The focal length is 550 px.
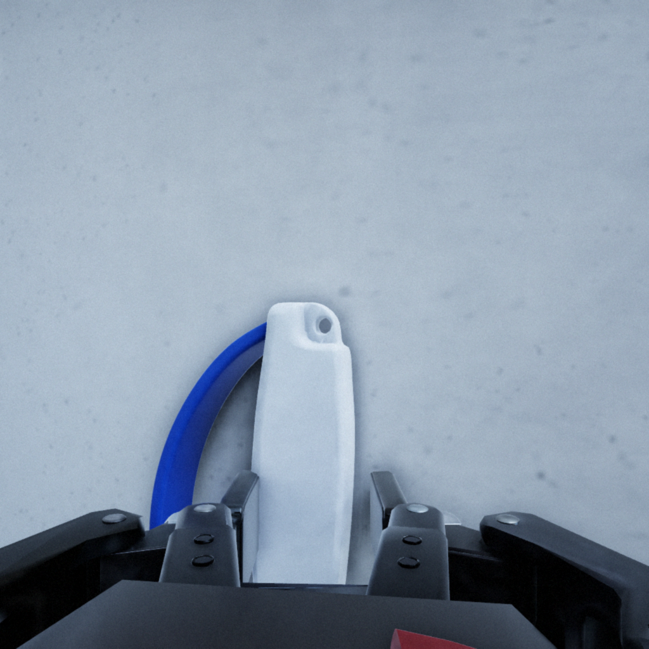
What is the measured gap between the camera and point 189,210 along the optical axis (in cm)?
19.3

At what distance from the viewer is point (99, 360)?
0.202m

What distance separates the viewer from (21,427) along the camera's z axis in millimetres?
212

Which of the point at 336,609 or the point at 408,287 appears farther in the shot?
the point at 408,287

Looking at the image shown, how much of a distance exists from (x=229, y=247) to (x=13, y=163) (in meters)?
0.103

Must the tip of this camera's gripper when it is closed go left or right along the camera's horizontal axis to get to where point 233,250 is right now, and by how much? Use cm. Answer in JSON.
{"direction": "left", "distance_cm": 2.8}

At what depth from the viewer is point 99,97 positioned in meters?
0.206

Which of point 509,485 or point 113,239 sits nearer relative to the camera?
point 509,485

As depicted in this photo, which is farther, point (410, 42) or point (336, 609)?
point (410, 42)

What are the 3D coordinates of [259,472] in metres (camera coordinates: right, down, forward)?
(-0.019, 0.044, 0.161)

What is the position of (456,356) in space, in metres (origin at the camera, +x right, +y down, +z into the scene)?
(0.040, 0.010, 0.164)

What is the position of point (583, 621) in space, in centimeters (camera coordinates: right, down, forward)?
(4.5, 5.1, 9.4)

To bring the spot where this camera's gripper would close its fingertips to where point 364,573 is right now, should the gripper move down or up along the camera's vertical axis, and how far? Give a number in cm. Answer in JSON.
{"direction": "down", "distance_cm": 2.2}

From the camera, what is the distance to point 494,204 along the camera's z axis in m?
0.162

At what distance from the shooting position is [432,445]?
0.166m

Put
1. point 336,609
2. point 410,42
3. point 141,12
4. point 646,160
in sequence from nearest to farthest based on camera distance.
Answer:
point 336,609 < point 646,160 < point 410,42 < point 141,12

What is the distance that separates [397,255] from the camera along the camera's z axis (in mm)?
171

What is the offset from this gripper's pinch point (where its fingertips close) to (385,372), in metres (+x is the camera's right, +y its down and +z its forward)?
(0.022, -0.040, 0.002)

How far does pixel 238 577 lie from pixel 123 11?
0.207m

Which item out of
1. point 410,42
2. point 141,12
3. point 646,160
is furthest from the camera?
point 141,12

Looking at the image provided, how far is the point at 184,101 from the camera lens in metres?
0.195

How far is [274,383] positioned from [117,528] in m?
0.061

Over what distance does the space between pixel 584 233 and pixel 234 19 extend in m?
0.137

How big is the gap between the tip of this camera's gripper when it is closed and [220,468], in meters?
0.038

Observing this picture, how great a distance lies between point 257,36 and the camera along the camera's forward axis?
18.7cm

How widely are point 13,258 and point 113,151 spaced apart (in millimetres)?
60

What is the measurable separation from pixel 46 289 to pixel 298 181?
0.355 feet
